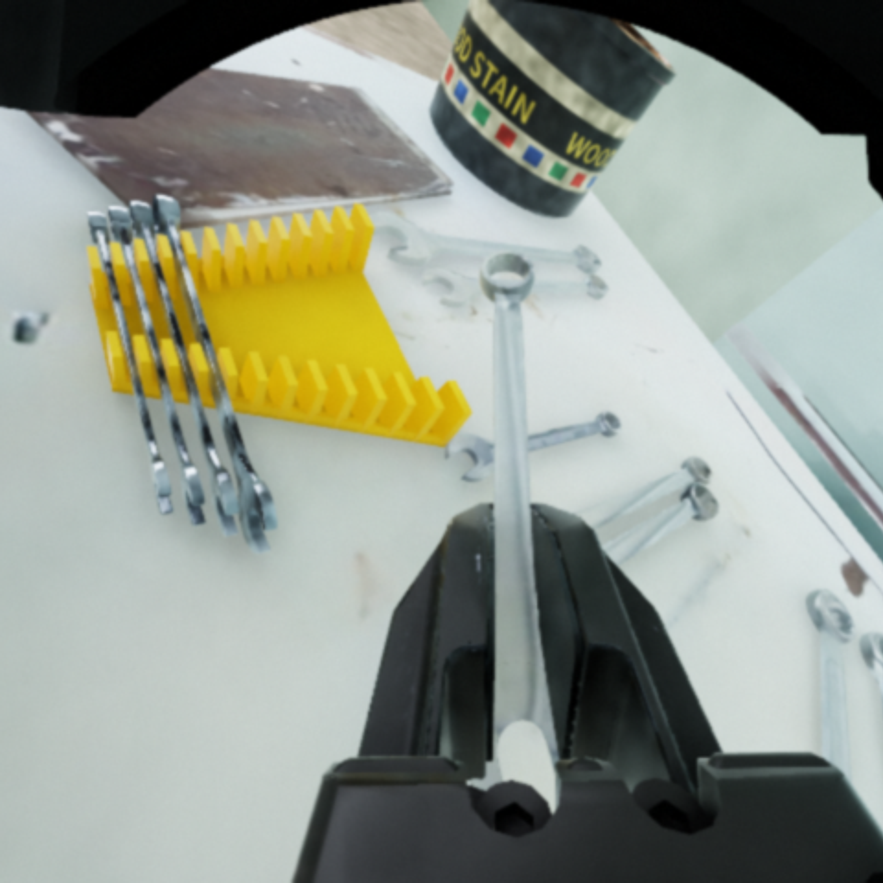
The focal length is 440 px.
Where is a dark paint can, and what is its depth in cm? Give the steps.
Position in the image: (525, 124)
Edge pixels: (458, 30), (617, 149)
Size in the image = √((617 - 458)² + (149 - 30)²) = 199 px
True size ≈ 13.9 cm
Distance = focal length × true size / size in the image = 440 × 13.9 / 199 = 30.7 cm
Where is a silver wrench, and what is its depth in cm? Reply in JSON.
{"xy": [260, 506], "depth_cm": 11.3}
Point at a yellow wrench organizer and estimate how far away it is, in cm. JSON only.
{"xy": [271, 357], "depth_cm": 15.8}
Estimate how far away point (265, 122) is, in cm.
22.7
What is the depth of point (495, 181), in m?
0.34
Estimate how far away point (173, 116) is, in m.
0.19
